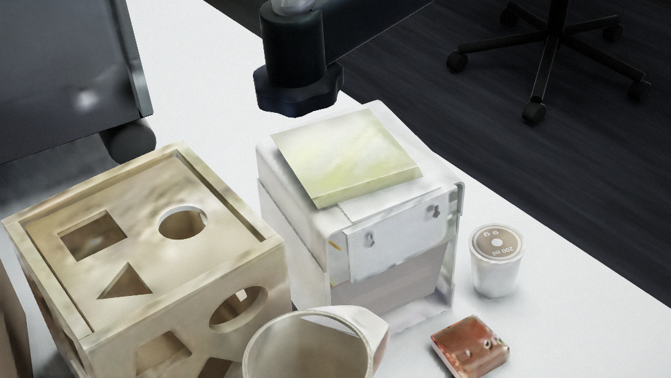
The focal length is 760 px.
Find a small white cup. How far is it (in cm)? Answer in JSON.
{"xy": [502, 252], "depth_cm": 60.7}
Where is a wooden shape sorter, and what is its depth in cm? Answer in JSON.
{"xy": [164, 193], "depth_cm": 54.1}
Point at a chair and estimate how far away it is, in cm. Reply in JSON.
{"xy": [531, 110], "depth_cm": 201.2}
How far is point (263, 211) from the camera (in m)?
0.613
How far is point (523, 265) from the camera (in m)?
0.659
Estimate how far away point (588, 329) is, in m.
0.606
